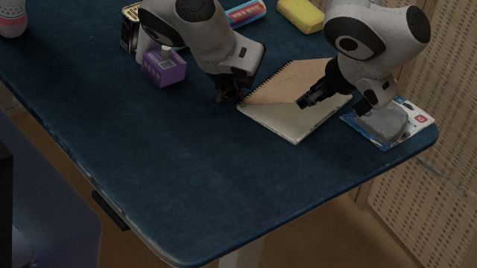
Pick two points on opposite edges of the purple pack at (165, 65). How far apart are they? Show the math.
True span: about 8.9 cm
Opposite edges: (143, 73), (183, 59)
Apparent span = sqrt((183 - 143)^2 + (73 - 59)^2) = 42 px
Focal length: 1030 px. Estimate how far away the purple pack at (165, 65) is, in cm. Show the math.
Distance from the camera = focal length * true span / apparent span = 1030 * 8.9 / 42 = 218.3 cm
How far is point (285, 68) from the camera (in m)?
2.20
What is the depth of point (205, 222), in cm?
185.6
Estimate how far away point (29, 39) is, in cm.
216.0
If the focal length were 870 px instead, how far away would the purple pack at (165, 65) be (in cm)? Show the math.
Distance from the camera = focal length * true span / apparent span = 870 * 8.9 / 42 = 184.4 cm
